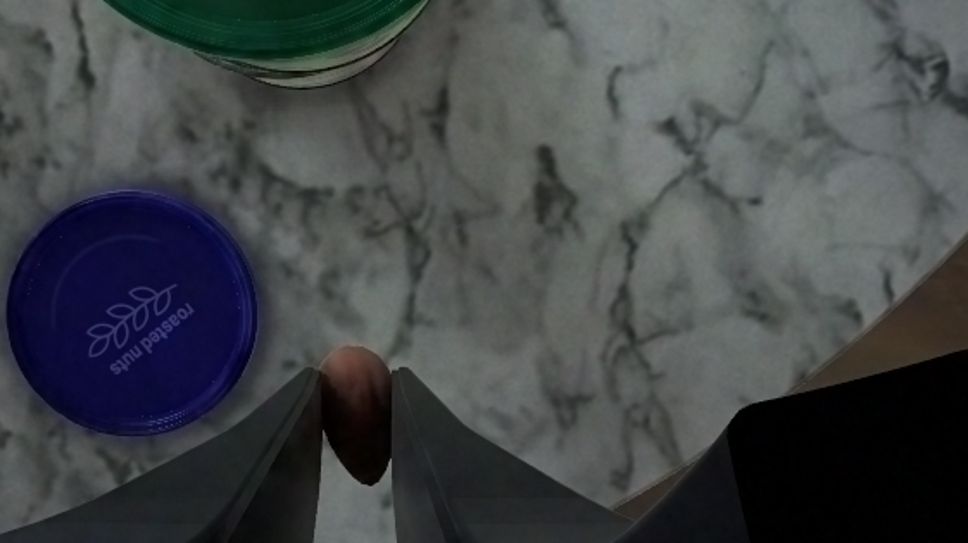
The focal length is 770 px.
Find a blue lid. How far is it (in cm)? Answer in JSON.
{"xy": [142, 319], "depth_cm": 26.9}
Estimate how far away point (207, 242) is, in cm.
26.7
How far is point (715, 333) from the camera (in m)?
0.274
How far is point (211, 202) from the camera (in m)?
0.270
